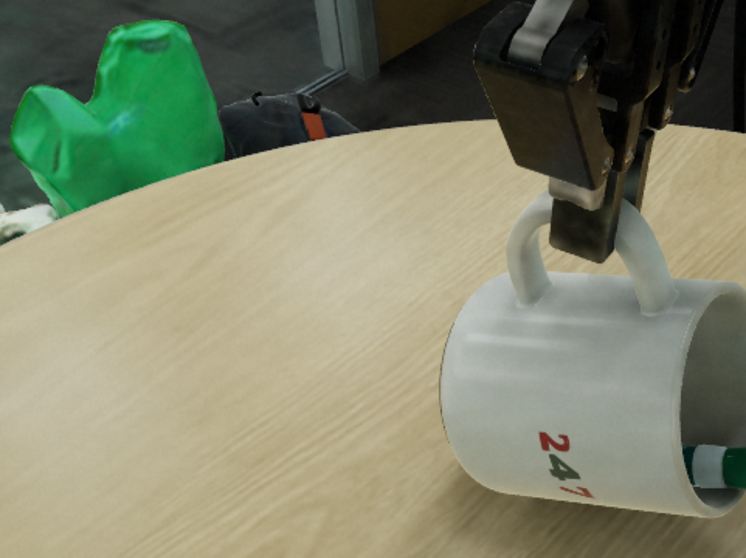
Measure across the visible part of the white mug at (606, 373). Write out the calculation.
True span ≈ 11.6 cm
Edge pixels: (590, 503), (628, 201)
Apparent span = sqrt((628 - 590)^2 + (503 - 201)^2) = 304 px
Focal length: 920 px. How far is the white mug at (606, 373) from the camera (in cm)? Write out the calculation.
Distance = focal length * true span / apparent span = 920 * 11.6 / 304 = 35.1 cm
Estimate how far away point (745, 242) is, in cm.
54.7
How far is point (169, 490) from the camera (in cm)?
43.9
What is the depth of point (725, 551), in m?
0.399
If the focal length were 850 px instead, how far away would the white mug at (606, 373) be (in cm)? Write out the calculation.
Distance = focal length * true span / apparent span = 850 * 11.6 / 304 = 32.4 cm
